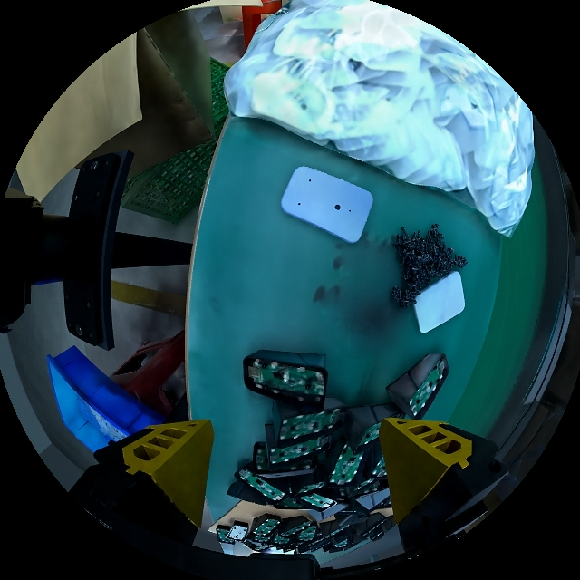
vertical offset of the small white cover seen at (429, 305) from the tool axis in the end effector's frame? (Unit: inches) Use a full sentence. The up/down offset of the small white cover seen at (429, 305) from the tool axis, in the gripper's frame, is 2.2in up.
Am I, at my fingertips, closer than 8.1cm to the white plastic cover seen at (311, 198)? No
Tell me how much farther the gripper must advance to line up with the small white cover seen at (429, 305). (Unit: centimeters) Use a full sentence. Along where the gripper points, the separation between its tips and the small white cover seen at (429, 305) is 7.7cm.
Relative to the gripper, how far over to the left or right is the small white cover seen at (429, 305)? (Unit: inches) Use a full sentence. The TCP must translate sideways to align with the small white cover seen at (429, 305), by 5.0in to the right.
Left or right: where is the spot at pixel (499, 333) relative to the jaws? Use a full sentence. From the hand's current position, the spot at pixel (499, 333) is to the right.
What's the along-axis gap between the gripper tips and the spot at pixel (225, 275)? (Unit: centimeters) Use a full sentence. In the gripper's forward direction, the gap from the tips to the spot at pixel (225, 275) measures 7.8cm.
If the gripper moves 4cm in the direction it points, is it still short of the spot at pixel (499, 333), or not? Yes
